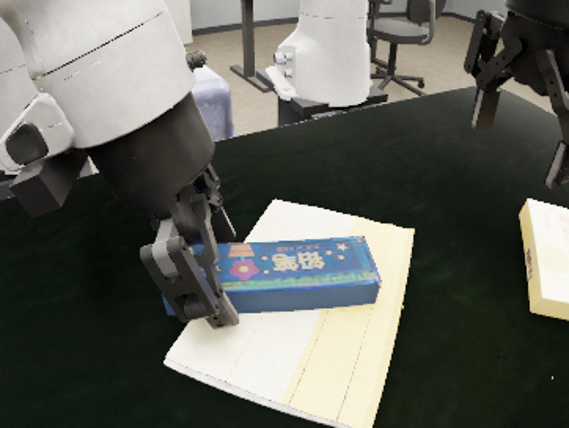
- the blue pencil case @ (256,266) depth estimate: 0.299m
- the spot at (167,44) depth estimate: 0.178m
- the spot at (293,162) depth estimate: 0.482m
